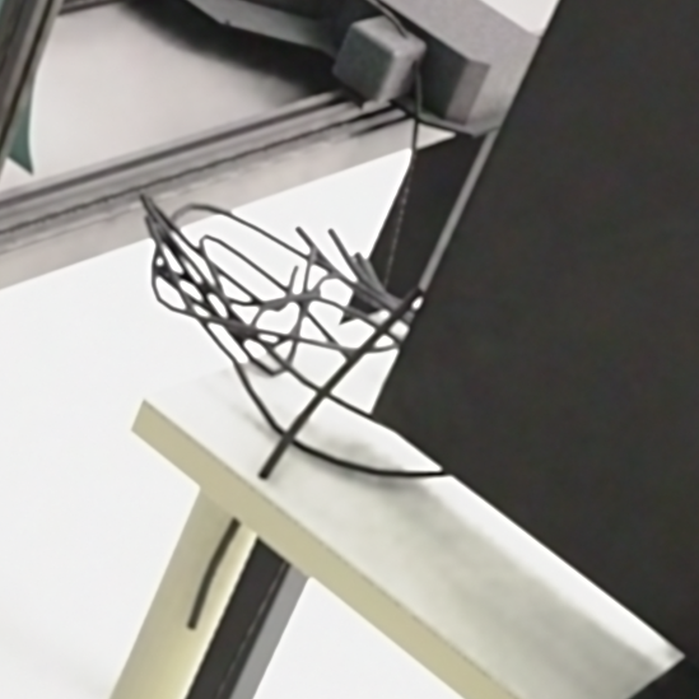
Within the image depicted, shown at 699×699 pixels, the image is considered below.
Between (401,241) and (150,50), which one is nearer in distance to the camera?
(150,50)

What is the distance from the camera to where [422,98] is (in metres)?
1.584

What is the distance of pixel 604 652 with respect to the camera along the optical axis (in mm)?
1263

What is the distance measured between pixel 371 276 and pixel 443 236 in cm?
47.2

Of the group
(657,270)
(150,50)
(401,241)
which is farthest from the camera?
(401,241)

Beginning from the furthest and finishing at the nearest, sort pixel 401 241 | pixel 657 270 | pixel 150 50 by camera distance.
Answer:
pixel 401 241 > pixel 150 50 > pixel 657 270

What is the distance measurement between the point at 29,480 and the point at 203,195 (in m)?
1.007

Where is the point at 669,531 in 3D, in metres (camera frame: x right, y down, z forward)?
(0.152, 0.087, 1.232)

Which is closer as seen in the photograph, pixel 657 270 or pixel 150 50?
pixel 657 270

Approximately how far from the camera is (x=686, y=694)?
1.238m

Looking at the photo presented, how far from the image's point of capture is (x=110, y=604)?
7.628 feet

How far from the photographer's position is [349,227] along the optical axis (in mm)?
3057

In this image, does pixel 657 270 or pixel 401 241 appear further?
pixel 401 241

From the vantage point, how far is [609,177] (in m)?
1.202

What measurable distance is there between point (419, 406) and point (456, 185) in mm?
619

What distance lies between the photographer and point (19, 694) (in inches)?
86.01

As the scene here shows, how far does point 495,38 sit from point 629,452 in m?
0.437

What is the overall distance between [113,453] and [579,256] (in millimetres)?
1343

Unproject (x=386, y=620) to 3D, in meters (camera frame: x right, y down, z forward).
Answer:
(0.018, 0.130, 1.245)

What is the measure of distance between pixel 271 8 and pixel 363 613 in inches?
20.04

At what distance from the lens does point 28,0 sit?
122.5 cm

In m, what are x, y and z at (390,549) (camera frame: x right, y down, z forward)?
(0.020, 0.098, 1.268)

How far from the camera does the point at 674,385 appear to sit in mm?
1210
